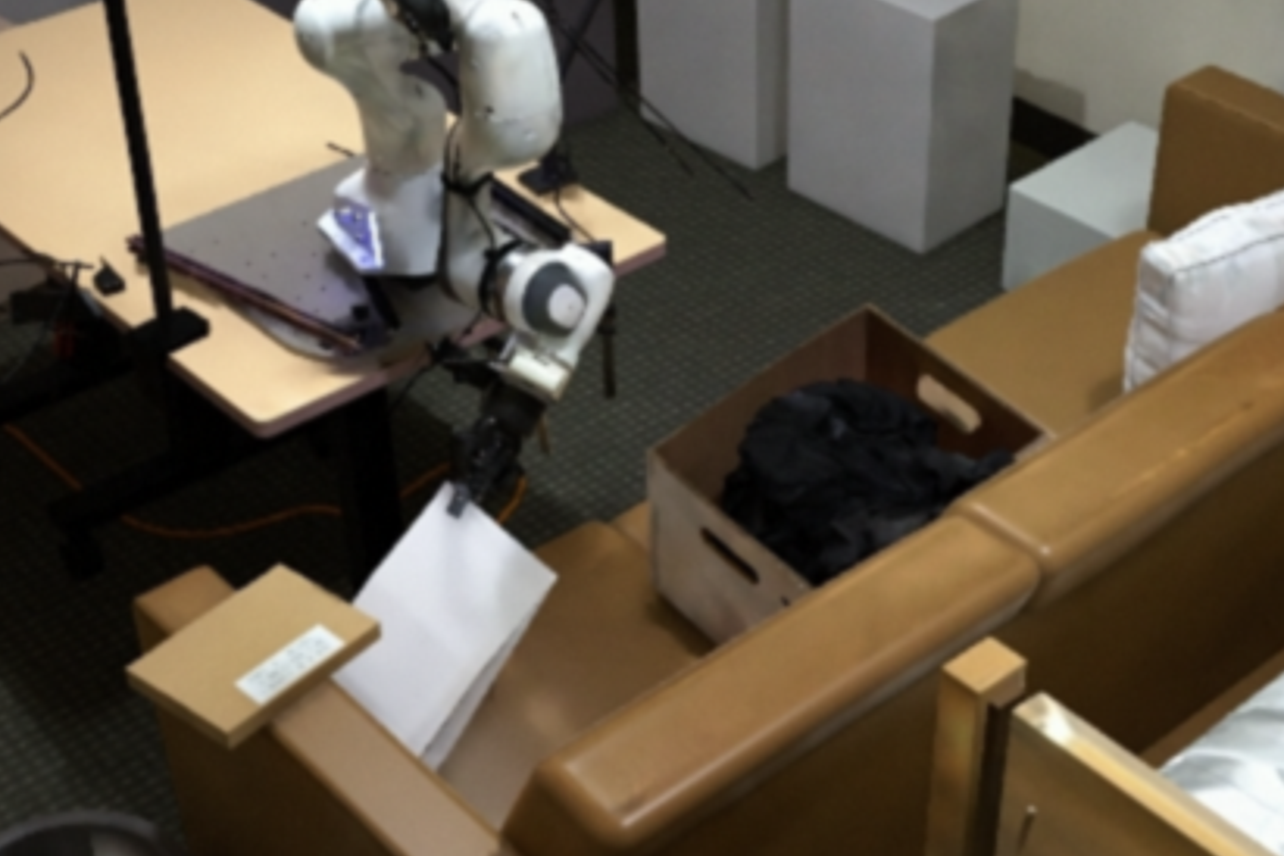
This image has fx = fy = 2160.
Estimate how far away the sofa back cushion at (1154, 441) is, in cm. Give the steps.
True span ≈ 15.2 cm
Edges: (1124, 394), (1193, 502)
Span in the image = √((1193 − 1124)² + (502 − 394)²) = 128 px
Distance = focal length × true span ÷ span in the image = 2160 × 15.2 ÷ 128 = 256.5 cm
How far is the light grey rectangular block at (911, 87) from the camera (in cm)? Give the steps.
True span ≈ 45.6 cm
Edges: (787, 78), (1011, 96)
Span in the image = √((1011 − 787)² + (96 − 78)²) = 225 px
Distance = focal length × true span ÷ span in the image = 2160 × 45.6 ÷ 225 = 437.8 cm
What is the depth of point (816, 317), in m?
4.20
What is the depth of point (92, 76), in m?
3.42
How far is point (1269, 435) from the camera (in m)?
2.53
